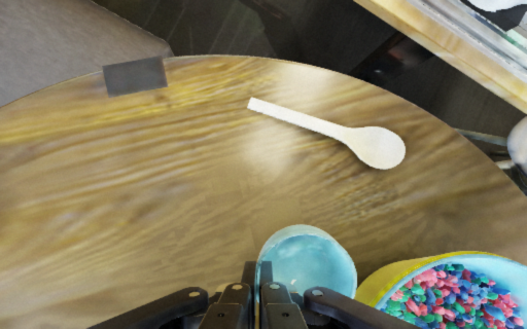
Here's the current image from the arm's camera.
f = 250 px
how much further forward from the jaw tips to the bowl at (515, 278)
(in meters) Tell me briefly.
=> 0.02 metres along the approach axis.
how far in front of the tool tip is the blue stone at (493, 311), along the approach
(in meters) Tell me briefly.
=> Estimated 0.03 metres.
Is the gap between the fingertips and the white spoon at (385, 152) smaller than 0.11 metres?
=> Nope.
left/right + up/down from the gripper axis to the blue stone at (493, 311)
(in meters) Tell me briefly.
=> Go 0.18 metres right and 0.04 metres down.
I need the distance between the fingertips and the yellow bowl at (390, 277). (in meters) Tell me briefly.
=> About 0.09 metres.
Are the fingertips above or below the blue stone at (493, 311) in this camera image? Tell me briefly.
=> The fingertips appear above the blue stone at (493, 311) in the camera image.
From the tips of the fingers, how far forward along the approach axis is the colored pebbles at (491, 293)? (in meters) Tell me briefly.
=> That'd be 0.04 metres.
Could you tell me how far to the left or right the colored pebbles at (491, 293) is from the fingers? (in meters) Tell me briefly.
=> It comes to 0.18 metres right.
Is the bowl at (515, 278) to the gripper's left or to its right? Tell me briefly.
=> Right, as far as I can tell.
